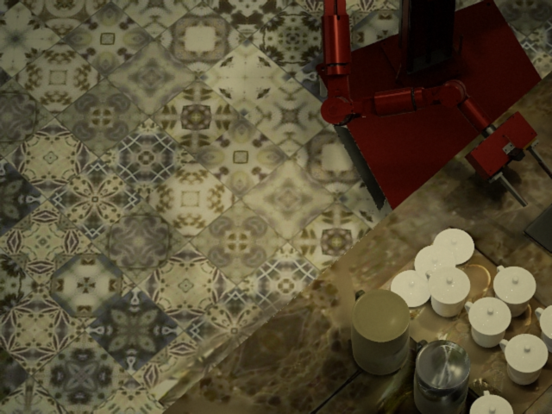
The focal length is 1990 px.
In camera coordinates, the white disc at pixel <448, 241> has a depth of 475 cm.
A straight line from the white disc at pixel <448, 241> to the olive jug at pixel <384, 350> would be 39 cm long.
Between the olive jug at pixel <384, 350> and the spot at pixel <265, 116>, the one lying at greater depth is the spot at pixel <265, 116>.
The range from the camera to the spot at pixel <325, 285> is 473 cm.
From the lens, the spot at pixel <479, 153> is about 466 cm away.
The camera is separated from the spot at pixel <444, 331> by 466 cm.
Between the spot at pixel <479, 153> and the spot at pixel <124, 411>, the distance is 139 cm.
The distance from the spot at pixel <407, 367> to the spot at pixel <444, 331> is 13 cm.
